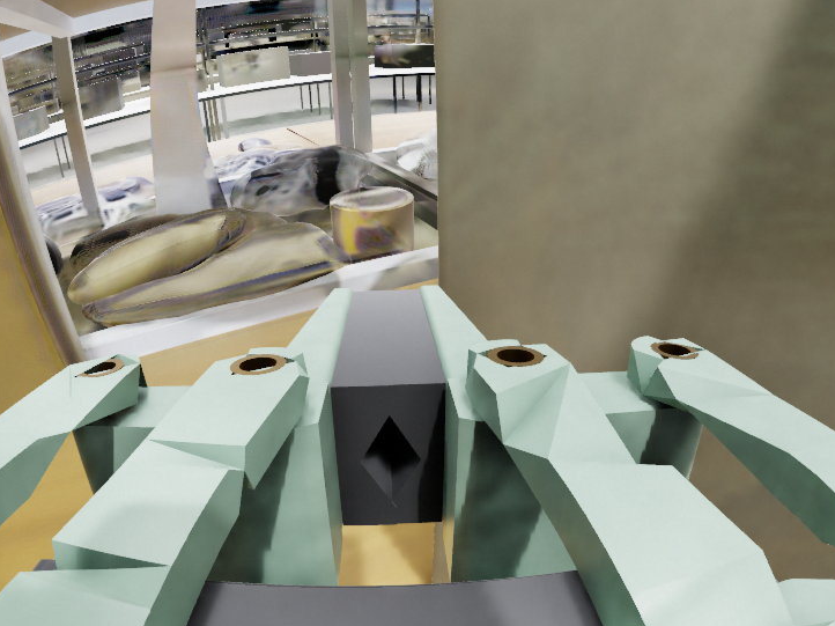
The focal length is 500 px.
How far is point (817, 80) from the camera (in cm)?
5.9
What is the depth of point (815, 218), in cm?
7.2
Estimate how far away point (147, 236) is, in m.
0.444
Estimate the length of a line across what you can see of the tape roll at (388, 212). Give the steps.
Physical span ≈ 8.1 cm
Edge pixels: (332, 227), (413, 220)
Apparent span = √((413 - 332)² + (227 - 220)²) = 81 px
